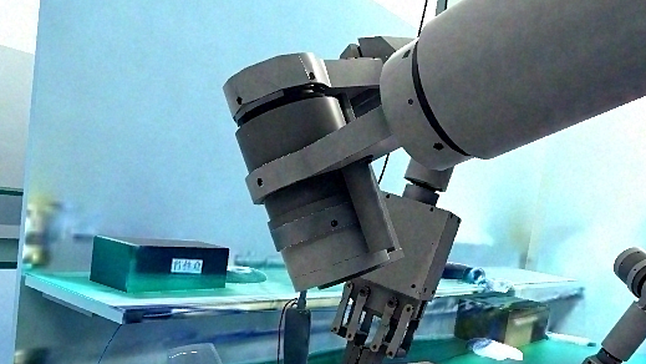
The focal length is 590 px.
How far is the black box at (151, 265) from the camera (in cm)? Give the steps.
Physical size ≈ 21.7 cm
Endpoints: (91, 263), (227, 268)
Size in the image = √((227 − 91)² + (268 − 263)²) = 136 px
Depth = focal length × physical size / size in the image = 590 × 21.7 / 136 = 94.1 cm
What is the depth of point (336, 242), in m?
0.351
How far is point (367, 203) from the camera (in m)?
0.347
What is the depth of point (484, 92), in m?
0.248
